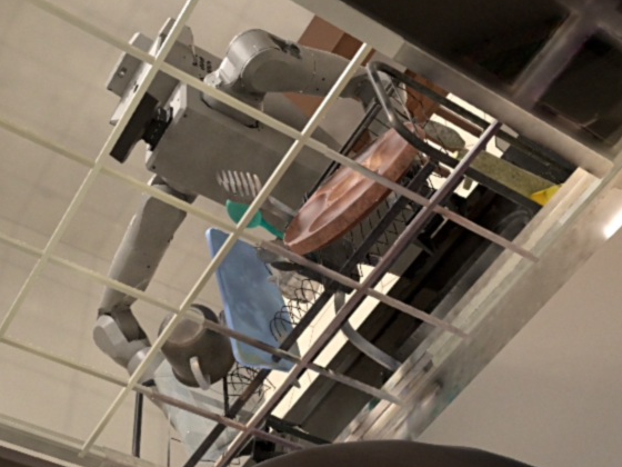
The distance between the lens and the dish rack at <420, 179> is 1.3 m.
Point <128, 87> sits 2.1 m from the camera.
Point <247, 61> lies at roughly 1.9 m from the camera.
